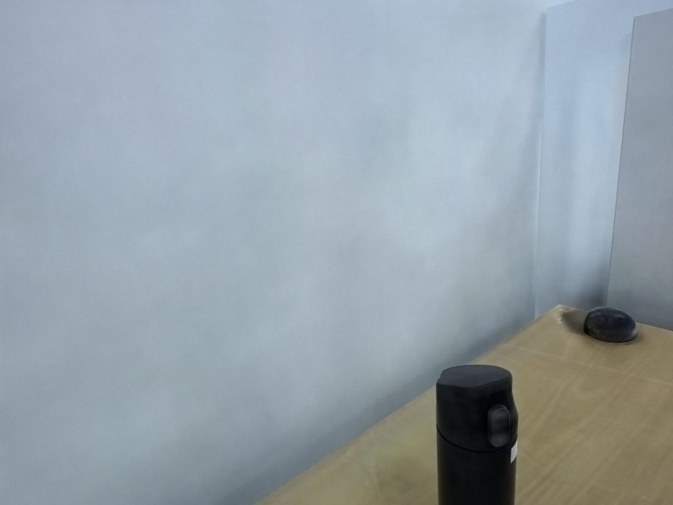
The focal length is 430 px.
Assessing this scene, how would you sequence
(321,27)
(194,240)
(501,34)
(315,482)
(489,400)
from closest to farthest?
(489,400), (194,240), (315,482), (321,27), (501,34)

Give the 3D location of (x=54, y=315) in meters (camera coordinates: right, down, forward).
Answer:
(-0.278, 0.062, 0.426)

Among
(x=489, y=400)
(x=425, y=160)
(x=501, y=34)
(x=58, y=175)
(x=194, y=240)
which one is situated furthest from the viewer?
(x=501, y=34)

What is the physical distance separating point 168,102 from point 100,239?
16.1 centimetres

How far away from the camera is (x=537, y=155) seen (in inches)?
39.53

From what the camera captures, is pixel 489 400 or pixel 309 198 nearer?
pixel 489 400

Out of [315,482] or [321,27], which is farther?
[321,27]

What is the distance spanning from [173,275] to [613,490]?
558mm

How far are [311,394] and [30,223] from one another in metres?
0.43

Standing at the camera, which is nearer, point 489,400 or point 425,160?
point 489,400

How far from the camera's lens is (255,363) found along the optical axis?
1.925ft

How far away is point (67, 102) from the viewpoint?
406mm

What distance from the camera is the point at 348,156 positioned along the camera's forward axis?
638mm

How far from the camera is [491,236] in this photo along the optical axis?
928mm

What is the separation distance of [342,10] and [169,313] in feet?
1.51

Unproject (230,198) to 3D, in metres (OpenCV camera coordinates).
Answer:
(-0.130, -0.066, 0.527)

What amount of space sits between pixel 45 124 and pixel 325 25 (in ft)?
1.19

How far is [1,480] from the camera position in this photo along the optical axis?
41.8 centimetres

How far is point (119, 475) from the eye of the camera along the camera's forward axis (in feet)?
1.61

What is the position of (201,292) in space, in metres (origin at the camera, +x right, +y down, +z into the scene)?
(-0.163, 0.048, 0.521)

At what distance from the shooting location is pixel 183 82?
1.544 ft

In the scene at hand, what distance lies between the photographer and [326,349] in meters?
0.67

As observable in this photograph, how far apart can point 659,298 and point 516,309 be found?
28.7cm
